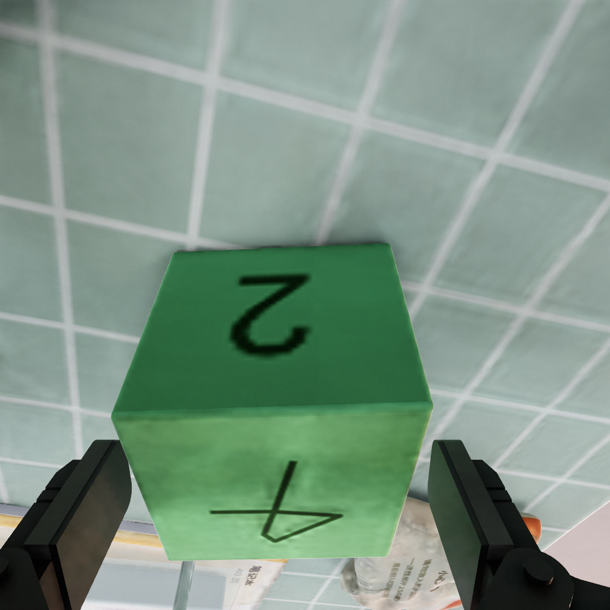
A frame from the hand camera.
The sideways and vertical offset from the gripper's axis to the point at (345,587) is 3.0 centimetres to the right and 15.2 centimetres down.
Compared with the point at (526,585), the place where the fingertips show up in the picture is higher.
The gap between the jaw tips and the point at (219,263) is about 5.9 centimetres.
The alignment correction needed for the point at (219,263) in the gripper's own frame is 1.8 centimetres to the left and 5.2 centimetres up.
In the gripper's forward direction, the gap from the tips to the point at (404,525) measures 5.7 centimetres.
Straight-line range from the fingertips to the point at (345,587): 17.3 centimetres.
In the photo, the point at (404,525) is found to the right of the gripper.
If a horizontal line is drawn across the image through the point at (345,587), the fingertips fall above it.
